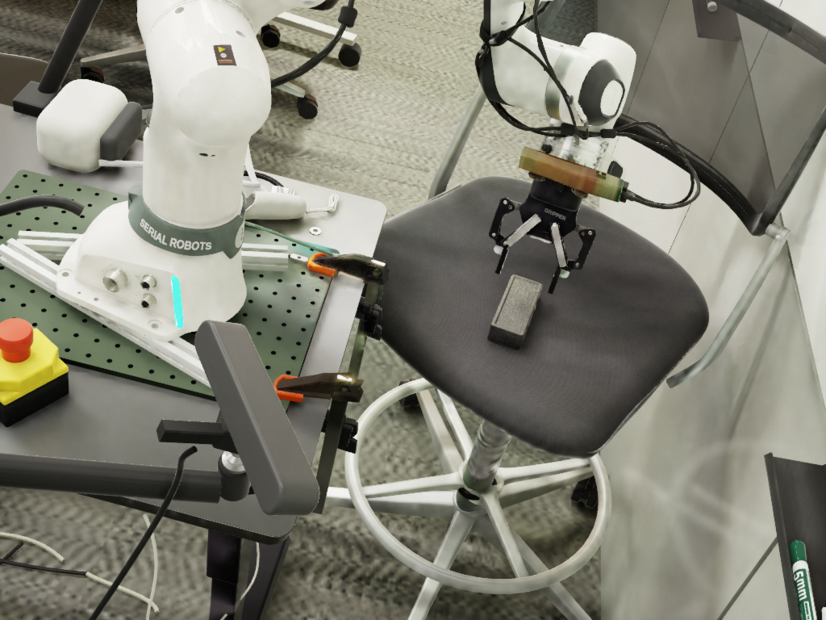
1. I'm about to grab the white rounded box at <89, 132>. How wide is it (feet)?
0.5 ft.
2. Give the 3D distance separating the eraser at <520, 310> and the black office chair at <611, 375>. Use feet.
0.5 ft.
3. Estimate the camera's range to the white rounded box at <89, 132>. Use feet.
4.7 ft.
